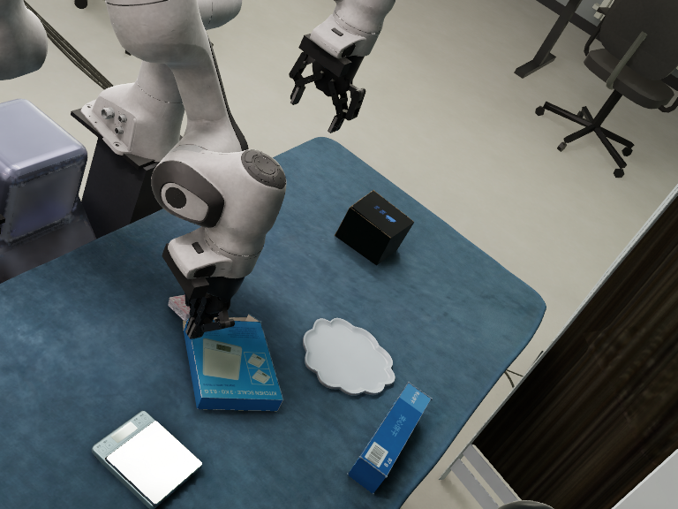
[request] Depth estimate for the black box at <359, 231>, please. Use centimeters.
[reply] 173 cm
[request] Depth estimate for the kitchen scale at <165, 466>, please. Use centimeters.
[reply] 116 cm
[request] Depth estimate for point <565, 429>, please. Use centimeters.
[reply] 203 cm
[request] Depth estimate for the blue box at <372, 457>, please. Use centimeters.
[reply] 128 cm
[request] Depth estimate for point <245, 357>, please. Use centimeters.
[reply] 135 cm
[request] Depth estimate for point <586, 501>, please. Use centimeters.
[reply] 202 cm
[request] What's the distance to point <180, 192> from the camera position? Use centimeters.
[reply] 108 cm
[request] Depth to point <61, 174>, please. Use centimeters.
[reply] 157 cm
